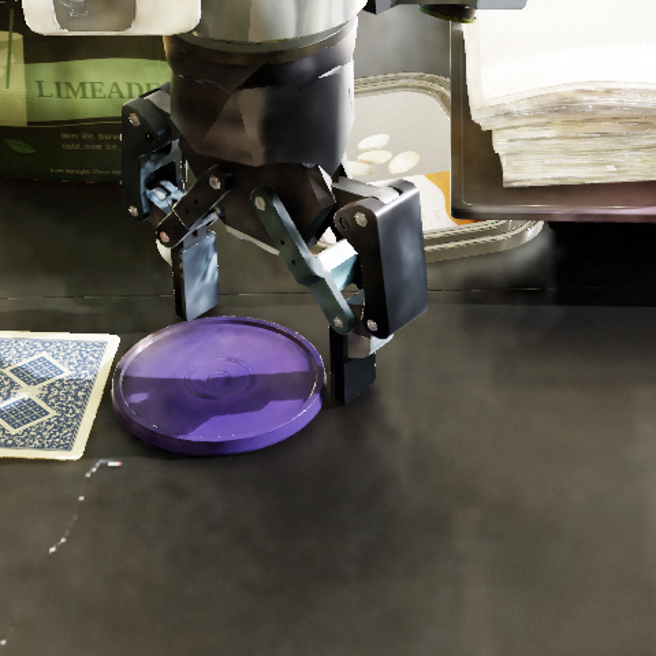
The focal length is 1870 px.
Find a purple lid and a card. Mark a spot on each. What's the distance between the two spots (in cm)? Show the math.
Purple lid: pixel (260, 398), depth: about 77.7 cm
Card: pixel (37, 398), depth: about 79.2 cm
Gap across the image: about 9.4 cm
Depth gap = 79.2 - 77.7 = 1.5 cm
Total distance = sqrt(gap across the image^2 + depth gap^2) = sqrt(9.4^2 + 1.5^2) = 9.5 cm
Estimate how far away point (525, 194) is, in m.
0.84
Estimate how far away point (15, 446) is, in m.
0.77
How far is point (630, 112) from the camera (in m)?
0.80
